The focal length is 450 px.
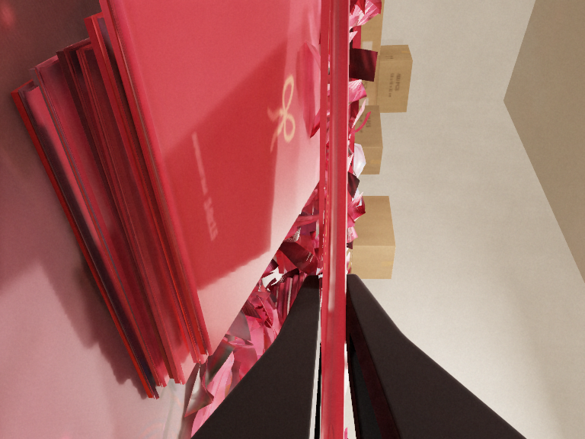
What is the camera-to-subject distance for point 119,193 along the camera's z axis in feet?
0.462

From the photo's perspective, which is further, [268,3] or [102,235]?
[268,3]

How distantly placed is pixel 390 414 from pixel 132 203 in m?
0.107

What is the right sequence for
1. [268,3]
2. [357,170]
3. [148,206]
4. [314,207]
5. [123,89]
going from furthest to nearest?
[357,170] > [314,207] > [268,3] > [148,206] > [123,89]

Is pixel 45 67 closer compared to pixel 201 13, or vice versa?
pixel 45 67

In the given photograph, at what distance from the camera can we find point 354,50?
36.3cm

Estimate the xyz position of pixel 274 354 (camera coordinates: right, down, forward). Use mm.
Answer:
(-3, 23, 78)

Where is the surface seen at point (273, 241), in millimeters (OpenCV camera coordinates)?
(-10, 11, 231)

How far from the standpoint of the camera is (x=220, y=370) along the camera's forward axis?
0.289m

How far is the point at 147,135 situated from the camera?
125mm

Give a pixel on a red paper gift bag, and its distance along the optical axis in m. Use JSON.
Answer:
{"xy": [334, 380], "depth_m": 0.127}

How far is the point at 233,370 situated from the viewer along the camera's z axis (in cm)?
32.8

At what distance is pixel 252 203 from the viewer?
0.196 metres

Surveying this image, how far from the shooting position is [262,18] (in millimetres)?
172

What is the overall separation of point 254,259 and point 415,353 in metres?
0.139

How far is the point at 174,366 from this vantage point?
0.187 m

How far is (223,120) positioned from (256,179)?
0.041m
